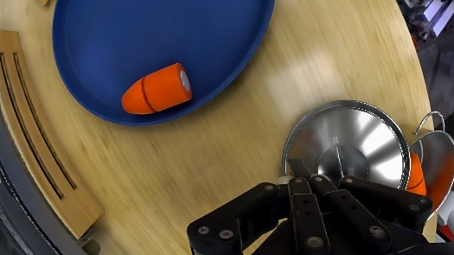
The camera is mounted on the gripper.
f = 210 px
Operator: How far up or down in the gripper frame must the TCP shift to be aligned with the blue plate @ (203, 22)?
Robot: That's 0.123 m up, gripper frame.
Operator: How far up or down in the gripper frame must the TCP shift to be aligned with the spot at (54, 79)?
Robot: That's 0.089 m up, gripper frame.
Operator: What side-to-side motion aligns the claw with the blue plate @ (203, 22)?
Robot: 0.076 m to the left.
Operator: Which side of the fingers is the spot at (54, 79) on, and how far over?
Robot: That's 0.275 m to the left.
Operator: What is the distance between the camera and the blue plate @ (203, 22)?
Robot: Depth: 0.171 m.
